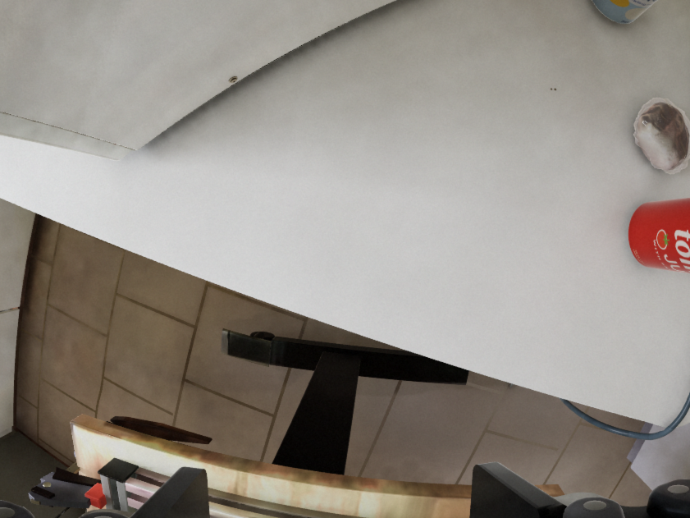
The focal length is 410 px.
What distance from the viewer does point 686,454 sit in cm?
77.8

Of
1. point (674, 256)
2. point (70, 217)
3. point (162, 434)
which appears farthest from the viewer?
point (162, 434)

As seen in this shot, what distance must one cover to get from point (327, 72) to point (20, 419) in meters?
1.890

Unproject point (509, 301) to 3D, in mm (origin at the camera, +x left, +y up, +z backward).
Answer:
(-153, -39, -356)

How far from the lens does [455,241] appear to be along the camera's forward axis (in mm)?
357

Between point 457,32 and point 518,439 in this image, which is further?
point 518,439

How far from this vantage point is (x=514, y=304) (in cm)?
35.6

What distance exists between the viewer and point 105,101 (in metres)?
0.256

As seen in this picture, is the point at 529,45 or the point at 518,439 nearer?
the point at 529,45

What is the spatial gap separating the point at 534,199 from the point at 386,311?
0.174 metres

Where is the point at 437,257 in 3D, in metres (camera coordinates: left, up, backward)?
(-0.083, 0.002, -0.359)

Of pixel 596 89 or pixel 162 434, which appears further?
pixel 162 434

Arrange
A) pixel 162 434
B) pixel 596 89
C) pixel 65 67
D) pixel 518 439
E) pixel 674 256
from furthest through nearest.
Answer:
pixel 518 439 > pixel 162 434 > pixel 596 89 > pixel 674 256 > pixel 65 67

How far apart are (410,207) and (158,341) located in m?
1.097

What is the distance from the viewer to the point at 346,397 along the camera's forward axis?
679 millimetres

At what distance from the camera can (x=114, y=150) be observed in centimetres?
33.5

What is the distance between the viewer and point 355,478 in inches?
15.95

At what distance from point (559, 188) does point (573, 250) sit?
60 mm

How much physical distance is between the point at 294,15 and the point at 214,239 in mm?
216

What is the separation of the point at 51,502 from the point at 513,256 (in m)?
0.575

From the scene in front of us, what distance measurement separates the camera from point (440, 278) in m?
0.360

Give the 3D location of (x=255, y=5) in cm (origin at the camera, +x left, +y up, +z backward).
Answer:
(6.1, 18.3, -24.8)

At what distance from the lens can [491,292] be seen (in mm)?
357
